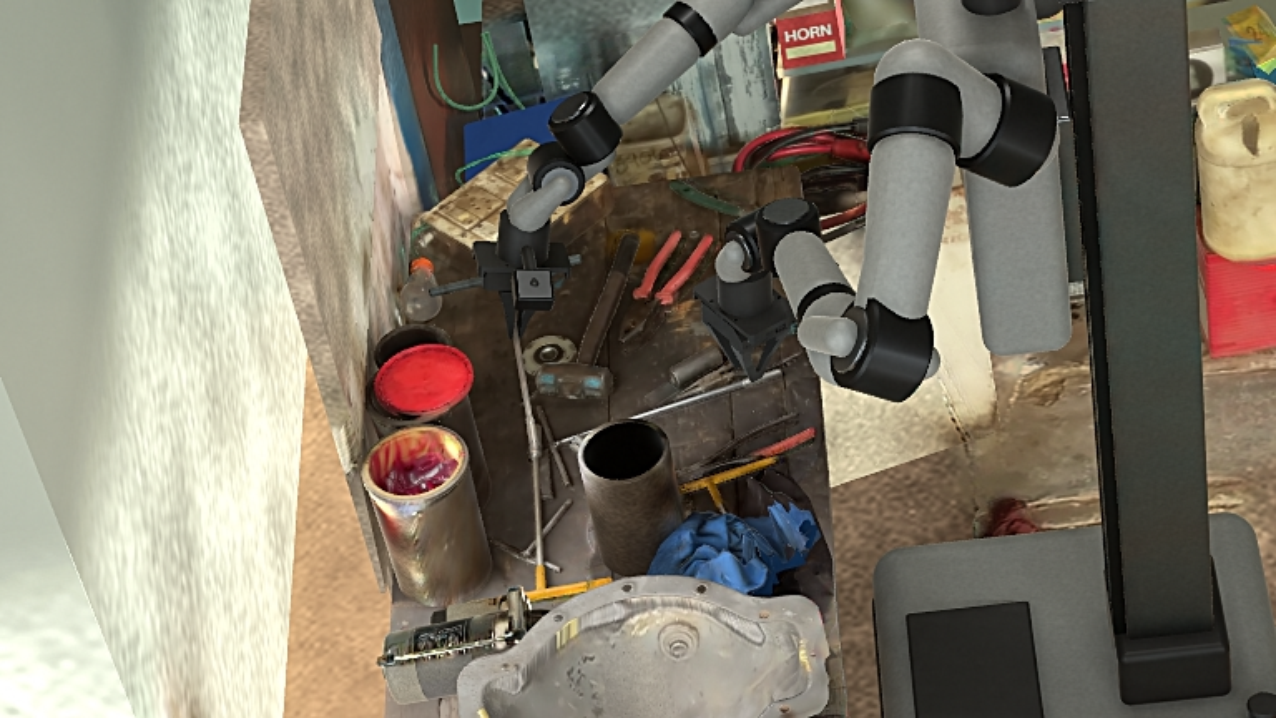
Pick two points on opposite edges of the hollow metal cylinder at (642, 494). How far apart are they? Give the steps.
Physical size ≈ 9.5 cm
Edge pixels: (588, 505), (677, 487)
Apparent size = √((677 − 588)² + (505 − 487)²) = 91 px
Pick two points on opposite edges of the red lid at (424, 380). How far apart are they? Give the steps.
Physical size ≈ 10.5 cm
Edge pixels: (376, 397), (471, 365)
Apparent size = √((471 − 376)² + (397 − 365)²) = 100 px
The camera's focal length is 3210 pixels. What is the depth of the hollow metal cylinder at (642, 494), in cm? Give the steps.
Distance = focal length × physical size ÷ apparent size = 3210 × 9.5 ÷ 91 = 335.1 cm
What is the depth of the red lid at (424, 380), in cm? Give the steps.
Distance = focal length × physical size ÷ apparent size = 3210 × 10.5 ÷ 100 = 337.1 cm
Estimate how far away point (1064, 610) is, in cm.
386.5
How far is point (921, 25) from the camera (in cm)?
314.8
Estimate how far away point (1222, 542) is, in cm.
390.7
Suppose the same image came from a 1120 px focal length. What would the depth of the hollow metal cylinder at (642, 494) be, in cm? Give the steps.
Distance = focal length × physical size ÷ apparent size = 1120 × 9.5 ÷ 91 = 116.9 cm
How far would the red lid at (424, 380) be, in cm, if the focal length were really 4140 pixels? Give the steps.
Distance = focal length × physical size ÷ apparent size = 4140 × 10.5 ÷ 100 = 434.7 cm
